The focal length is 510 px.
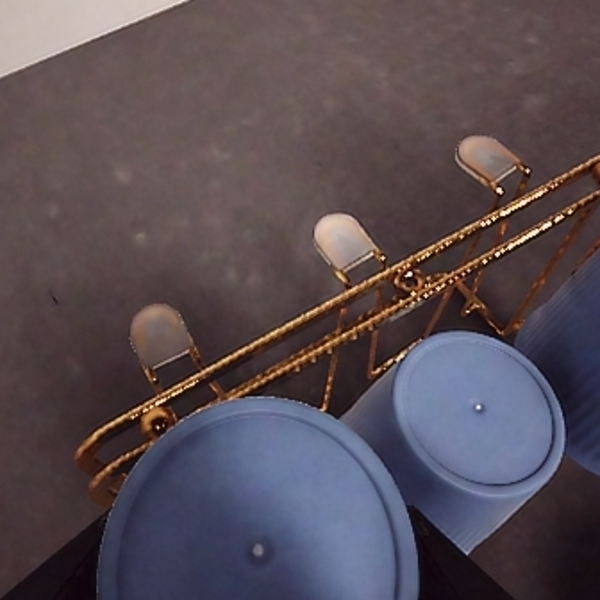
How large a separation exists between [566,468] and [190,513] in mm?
280

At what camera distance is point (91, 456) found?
0.494ft

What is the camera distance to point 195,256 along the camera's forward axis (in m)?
0.384

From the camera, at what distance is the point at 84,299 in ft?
1.208

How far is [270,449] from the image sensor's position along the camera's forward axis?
10.4 cm

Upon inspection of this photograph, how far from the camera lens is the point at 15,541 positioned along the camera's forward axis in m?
0.295

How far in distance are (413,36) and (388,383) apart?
1.445 feet

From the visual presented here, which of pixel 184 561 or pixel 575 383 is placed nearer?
pixel 184 561

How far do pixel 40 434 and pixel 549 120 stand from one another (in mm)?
465

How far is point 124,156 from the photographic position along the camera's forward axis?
1.423 ft

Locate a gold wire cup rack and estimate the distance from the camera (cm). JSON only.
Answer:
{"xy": [347, 240], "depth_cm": 21.3}

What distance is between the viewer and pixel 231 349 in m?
0.348

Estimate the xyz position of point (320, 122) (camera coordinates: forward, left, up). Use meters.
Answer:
(0.447, -0.018, 0.161)

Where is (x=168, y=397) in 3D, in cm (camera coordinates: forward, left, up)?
(14.9, 3.9, -2.8)

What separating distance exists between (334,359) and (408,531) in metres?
0.163

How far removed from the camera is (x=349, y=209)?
40.1 centimetres

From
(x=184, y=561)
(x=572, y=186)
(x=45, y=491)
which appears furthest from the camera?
(x=572, y=186)

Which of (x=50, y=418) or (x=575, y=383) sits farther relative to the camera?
(x=50, y=418)
